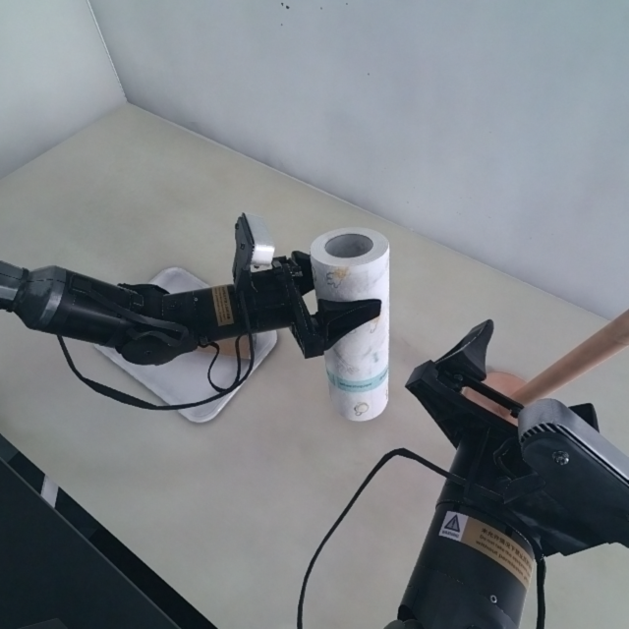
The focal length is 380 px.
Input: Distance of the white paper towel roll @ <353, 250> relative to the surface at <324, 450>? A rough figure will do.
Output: 30 cm
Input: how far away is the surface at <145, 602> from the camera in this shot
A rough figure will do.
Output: 43 cm
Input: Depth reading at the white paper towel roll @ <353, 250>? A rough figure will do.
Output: 42 cm
